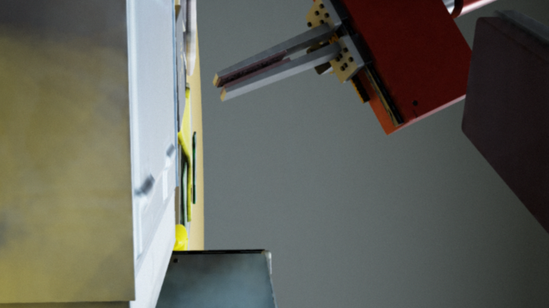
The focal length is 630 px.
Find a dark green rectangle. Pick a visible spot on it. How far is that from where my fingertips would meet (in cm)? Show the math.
Where the fingertips would meet: pixel (228, 79), depth ≈ 10.0 cm
Dark green rectangle: pixel (193, 156), depth ≈ 87.3 cm
Ahead = object depth − fingertip depth = 87.3 − 10.0 = 77.3 cm
Right of the fingertips ≈ -6.2 cm
Down from the fingertips ≈ 5.8 cm
Total distance = √(ahead² + right² + down²) = √(77.3² + (-6.2)² + 5.8²) = 77.8 cm
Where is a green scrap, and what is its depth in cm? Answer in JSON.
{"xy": [184, 187], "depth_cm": 81.6}
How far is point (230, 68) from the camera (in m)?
0.45
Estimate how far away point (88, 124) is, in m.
0.18
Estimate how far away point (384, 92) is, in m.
0.46
